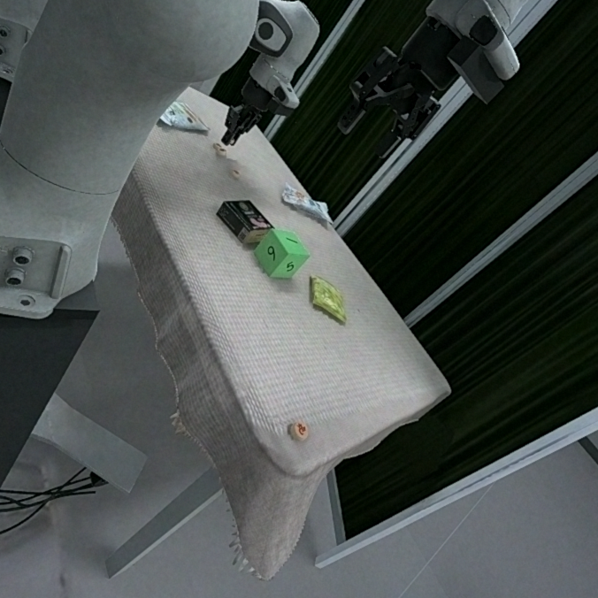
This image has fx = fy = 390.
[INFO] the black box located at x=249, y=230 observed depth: 75.4 cm
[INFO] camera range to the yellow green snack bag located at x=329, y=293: 81.5 cm
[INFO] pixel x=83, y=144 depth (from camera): 32.0 cm
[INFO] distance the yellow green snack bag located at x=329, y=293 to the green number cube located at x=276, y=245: 16.2 cm
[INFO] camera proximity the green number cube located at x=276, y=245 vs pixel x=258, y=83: the green number cube located at x=276, y=245
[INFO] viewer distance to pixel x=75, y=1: 23.4 cm
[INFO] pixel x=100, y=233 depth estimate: 42.4 cm
